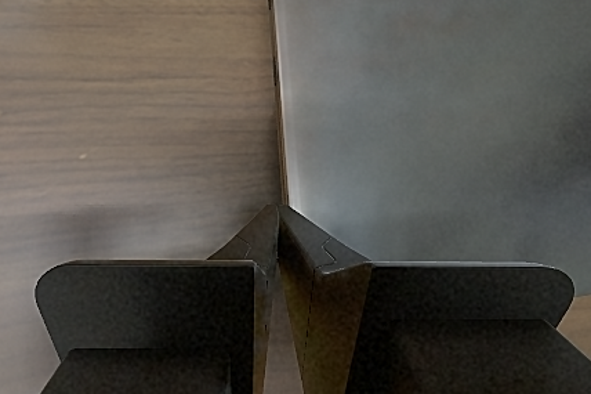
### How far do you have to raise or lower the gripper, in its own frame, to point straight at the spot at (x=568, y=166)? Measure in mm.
up 10

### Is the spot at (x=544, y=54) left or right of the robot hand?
right

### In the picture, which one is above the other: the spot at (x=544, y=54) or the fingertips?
the spot at (x=544, y=54)

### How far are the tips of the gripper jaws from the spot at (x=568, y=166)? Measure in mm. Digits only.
146

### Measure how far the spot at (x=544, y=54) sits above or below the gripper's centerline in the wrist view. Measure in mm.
up 60

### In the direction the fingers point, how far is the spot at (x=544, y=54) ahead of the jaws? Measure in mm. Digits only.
55

